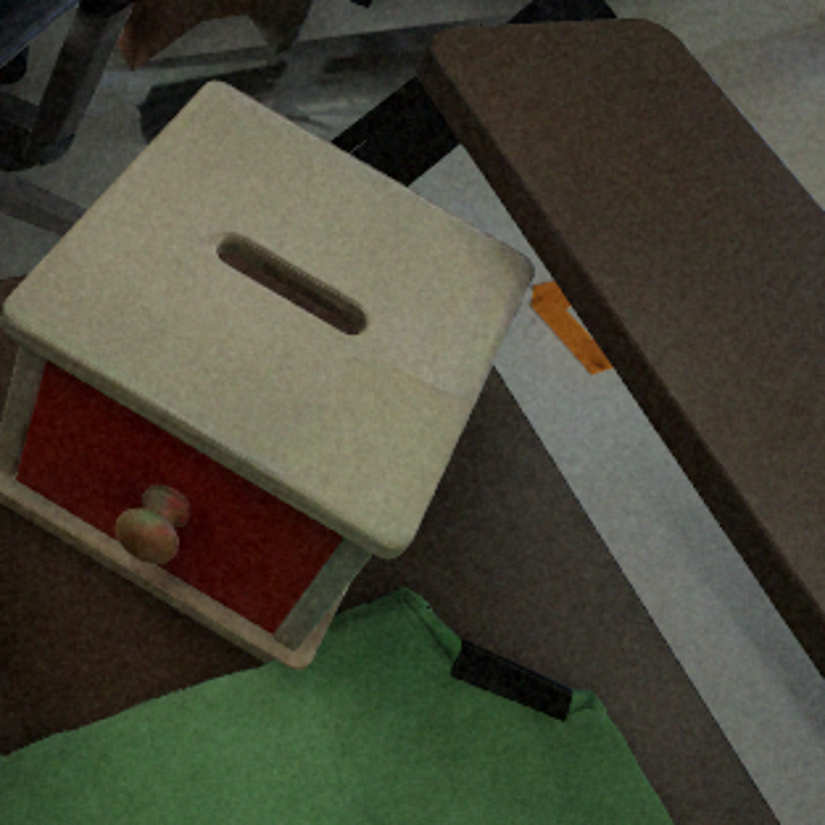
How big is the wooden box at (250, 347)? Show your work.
Real size ≈ 18.2 cm
Opposite edges: (119, 574), (359, 160)
Size in pixels = √((359 - 119)² + (574 - 160)²) = 479 px
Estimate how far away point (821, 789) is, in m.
1.326
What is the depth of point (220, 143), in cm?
45.3
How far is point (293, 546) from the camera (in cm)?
40.6
